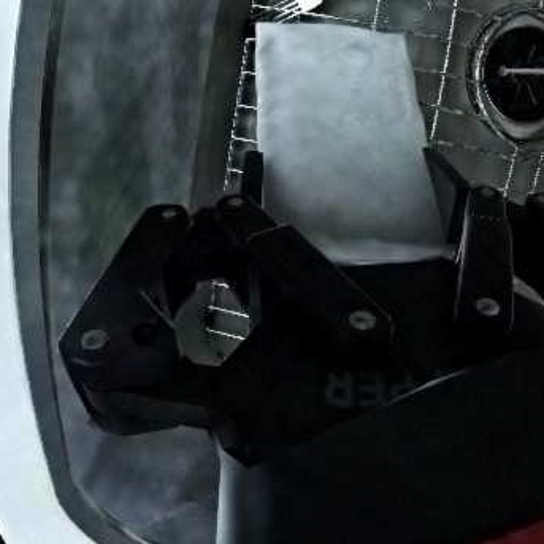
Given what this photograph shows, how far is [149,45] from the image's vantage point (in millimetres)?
207

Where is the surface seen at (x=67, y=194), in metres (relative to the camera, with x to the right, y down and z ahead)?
(-0.093, -0.031, 0.183)

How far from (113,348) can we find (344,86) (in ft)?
0.446

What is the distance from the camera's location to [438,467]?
4.0 cm

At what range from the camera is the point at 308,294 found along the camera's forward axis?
85 mm

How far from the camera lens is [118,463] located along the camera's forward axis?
0.308 metres

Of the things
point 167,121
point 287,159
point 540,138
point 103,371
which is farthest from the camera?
point 540,138

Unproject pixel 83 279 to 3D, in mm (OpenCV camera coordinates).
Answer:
(-99, 8, 218)

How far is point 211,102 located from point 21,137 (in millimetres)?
208

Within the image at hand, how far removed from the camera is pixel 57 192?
6.92 inches

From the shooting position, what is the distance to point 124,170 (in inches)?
8.98

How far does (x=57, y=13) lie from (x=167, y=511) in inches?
13.39

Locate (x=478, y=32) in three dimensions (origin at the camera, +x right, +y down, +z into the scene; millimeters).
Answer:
(177, -190, 298)

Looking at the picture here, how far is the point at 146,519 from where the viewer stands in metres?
0.298

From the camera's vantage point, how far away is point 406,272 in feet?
0.329

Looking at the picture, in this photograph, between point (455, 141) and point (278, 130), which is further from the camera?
point (455, 141)

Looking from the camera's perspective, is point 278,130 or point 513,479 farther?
point 278,130

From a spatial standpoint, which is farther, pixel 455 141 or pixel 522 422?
pixel 455 141

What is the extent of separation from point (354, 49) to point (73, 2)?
122 millimetres

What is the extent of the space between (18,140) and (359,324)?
0.455 ft

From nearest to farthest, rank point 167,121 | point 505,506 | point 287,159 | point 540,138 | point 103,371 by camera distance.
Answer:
point 505,506, point 103,371, point 287,159, point 167,121, point 540,138

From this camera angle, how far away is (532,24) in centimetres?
28.8

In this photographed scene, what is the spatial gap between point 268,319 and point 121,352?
31 millimetres
